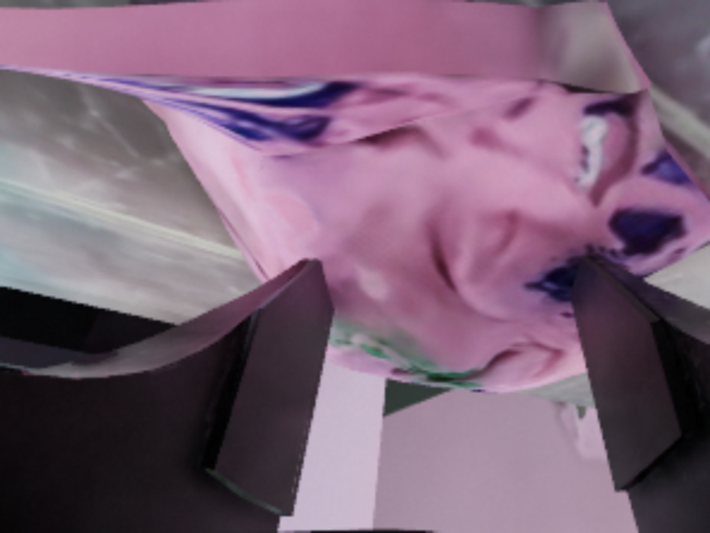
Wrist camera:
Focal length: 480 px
Figure out whether the spot at (555, 46) or the pink printed rag at (409, 206) is nearer the camera. Answer: the spot at (555, 46)
Figure out whether the spot at (53, 46) or the spot at (500, 278) is nearer the camera. Answer: the spot at (53, 46)
Figure out whether the spot at (622, 56) or the spot at (254, 127) is nearer the camera. Answer: the spot at (622, 56)
For this image, determine the depth of the spot at (484, 32). Answer: 8.8 centimeters
Looking at this photo, what's the depth of the spot at (206, 106)? Answer: 9.7 centimeters
need distance the spot at (622, 56) to the pink printed rag at (409, 206) Answer: 6.1 centimeters
